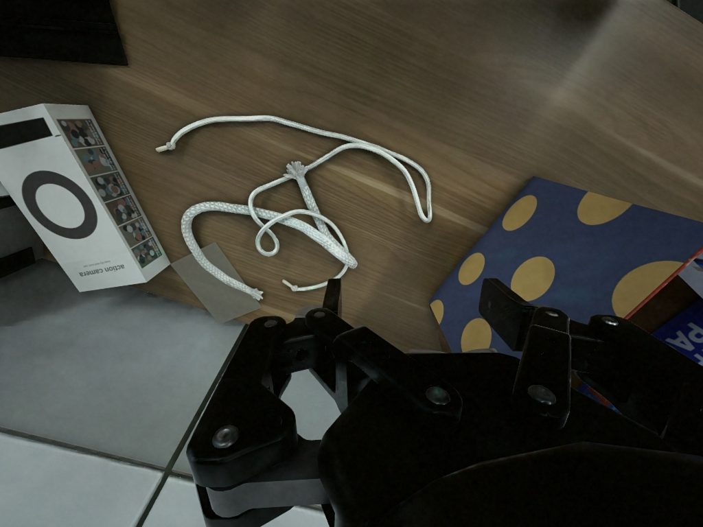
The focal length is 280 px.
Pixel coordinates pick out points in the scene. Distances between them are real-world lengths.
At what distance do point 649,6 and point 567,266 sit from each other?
29.7 cm

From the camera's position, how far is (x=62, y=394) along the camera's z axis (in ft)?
1.146

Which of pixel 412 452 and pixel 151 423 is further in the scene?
pixel 151 423

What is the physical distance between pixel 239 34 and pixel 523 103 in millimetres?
344

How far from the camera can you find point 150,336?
18.04 inches

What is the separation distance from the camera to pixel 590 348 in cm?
10.9

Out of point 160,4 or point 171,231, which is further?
point 171,231

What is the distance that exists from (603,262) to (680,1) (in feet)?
3.504

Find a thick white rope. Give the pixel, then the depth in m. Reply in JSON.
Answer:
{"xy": [218, 206], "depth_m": 0.405}

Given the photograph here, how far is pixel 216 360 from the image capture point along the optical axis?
1.540ft

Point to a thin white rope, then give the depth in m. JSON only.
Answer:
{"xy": [369, 147], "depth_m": 0.362}

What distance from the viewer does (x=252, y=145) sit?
0.377 m

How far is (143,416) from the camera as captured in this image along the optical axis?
0.364 metres

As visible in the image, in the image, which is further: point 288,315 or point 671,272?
point 288,315

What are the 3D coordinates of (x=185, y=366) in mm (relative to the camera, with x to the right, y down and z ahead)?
(-257, 160, 440)

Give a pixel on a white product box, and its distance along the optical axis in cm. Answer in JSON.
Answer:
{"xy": [90, 231], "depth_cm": 37.7}

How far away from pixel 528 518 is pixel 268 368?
0.244ft

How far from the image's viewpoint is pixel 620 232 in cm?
24.0

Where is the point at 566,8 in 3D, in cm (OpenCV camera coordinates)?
(23.0, -27.3, 30.4)

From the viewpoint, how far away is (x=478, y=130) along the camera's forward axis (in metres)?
0.361
